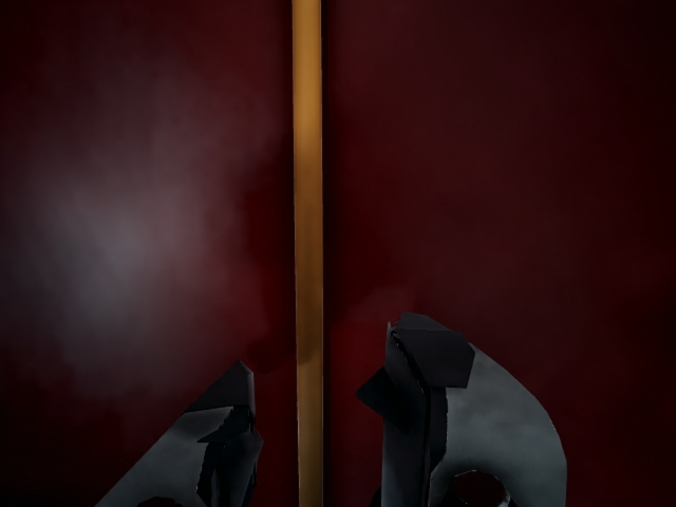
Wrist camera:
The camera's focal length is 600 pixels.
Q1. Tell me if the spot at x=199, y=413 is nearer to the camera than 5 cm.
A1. no

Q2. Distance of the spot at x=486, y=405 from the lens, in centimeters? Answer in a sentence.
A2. The spot at x=486, y=405 lies at roughly 8.9 cm from the camera.

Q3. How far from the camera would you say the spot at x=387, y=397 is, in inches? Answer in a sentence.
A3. Measured from the camera, the spot at x=387, y=397 is 4.0 in away.

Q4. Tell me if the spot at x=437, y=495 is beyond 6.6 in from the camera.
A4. no

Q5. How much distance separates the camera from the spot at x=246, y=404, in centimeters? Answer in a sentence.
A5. The z-distance from the camera to the spot at x=246, y=404 is 11.4 cm.

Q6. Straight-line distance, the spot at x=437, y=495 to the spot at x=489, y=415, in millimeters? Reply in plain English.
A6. Straight-line distance, the spot at x=437, y=495 to the spot at x=489, y=415: 14 mm.

